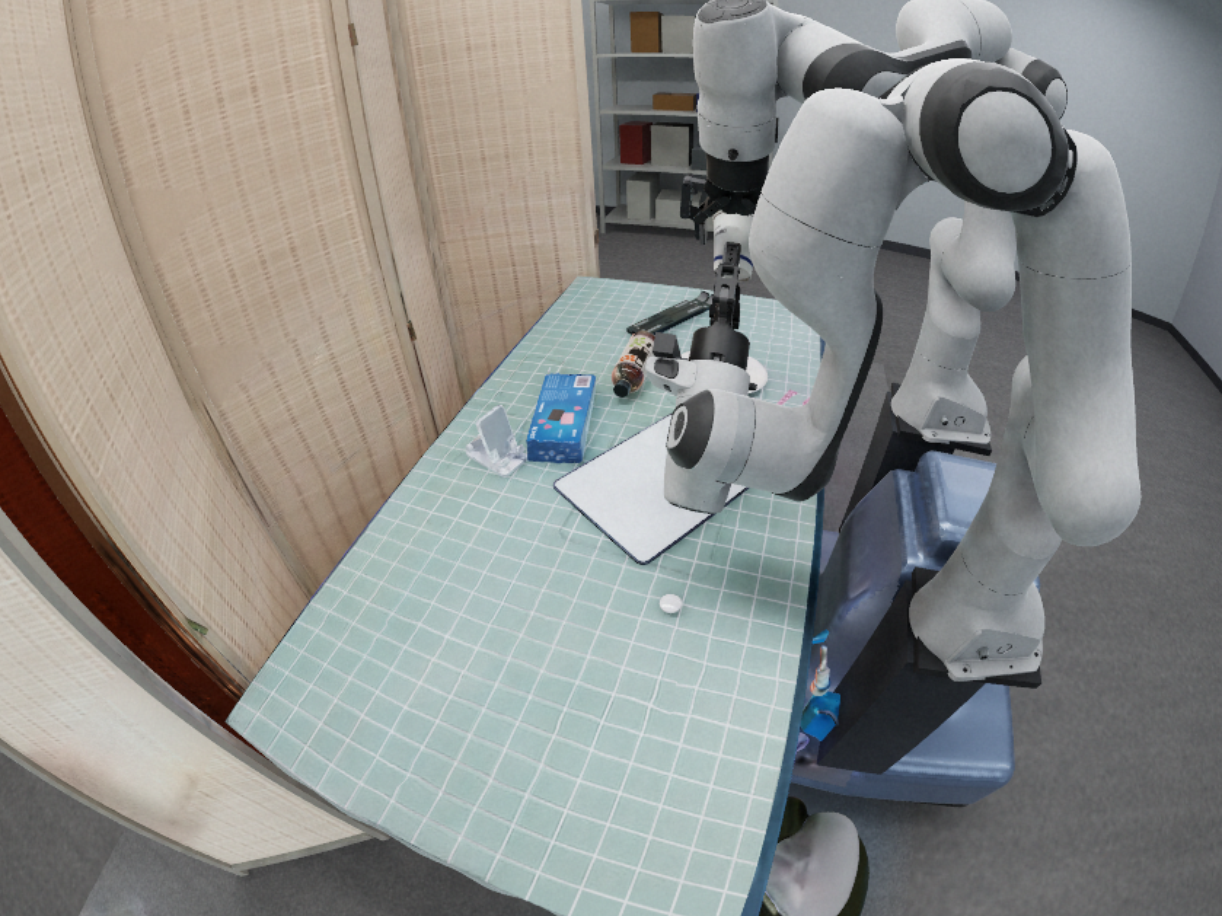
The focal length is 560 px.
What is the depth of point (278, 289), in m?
0.876
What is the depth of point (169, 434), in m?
0.703
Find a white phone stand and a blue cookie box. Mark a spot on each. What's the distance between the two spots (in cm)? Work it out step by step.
White phone stand: pixel (490, 453), depth ≈ 90.7 cm
Blue cookie box: pixel (549, 441), depth ≈ 91.2 cm
Offset in the image plane ≈ 10.0 cm
Depth offset = 91.2 - 90.7 = 0.5 cm
Distance = √(offset in the image plane² + depth offset²) = √(10.0² + 0.5²) = 10.0 cm
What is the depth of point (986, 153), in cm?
24.4
